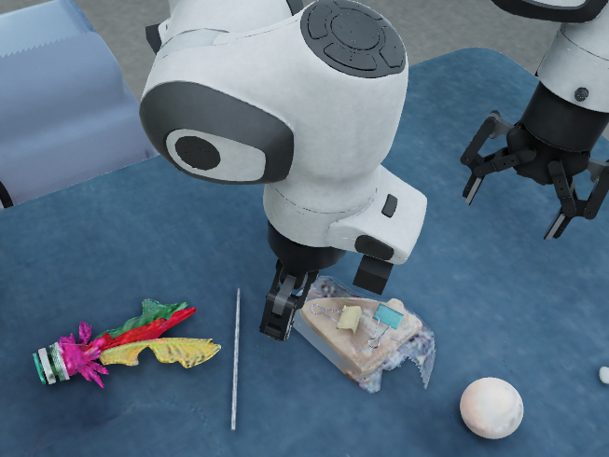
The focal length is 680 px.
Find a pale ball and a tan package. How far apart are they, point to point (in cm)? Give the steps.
Pale ball: at (489, 396), depth ≈ 69.8 cm
Tan package: at (408, 344), depth ≈ 77.2 cm
Offset across the image ≈ 8.0 cm
Depth offset = 77.2 - 69.8 = 7.4 cm
Total distance = √(offset across the image² + depth offset²) = √(8.0² + 7.4²) = 10.9 cm
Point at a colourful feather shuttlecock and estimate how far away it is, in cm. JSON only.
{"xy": [142, 332], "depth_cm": 75.4}
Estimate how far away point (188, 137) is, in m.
0.451
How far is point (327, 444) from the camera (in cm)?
72.1
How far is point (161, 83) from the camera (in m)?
0.444
